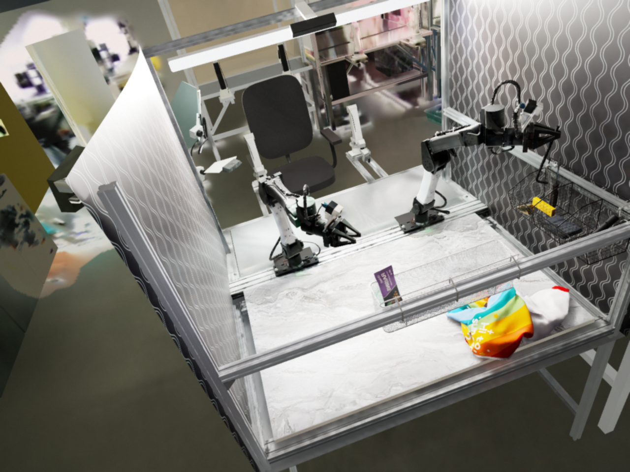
Question: depth of the snack wrapper at (384, 284)
Answer: Approximately 1.14m

Question: depth of the spot at pixel (558, 264)
Answer: Approximately 1.60m

Question: depth of the white mesh basket at (376, 308)
Answer: Approximately 1.14m

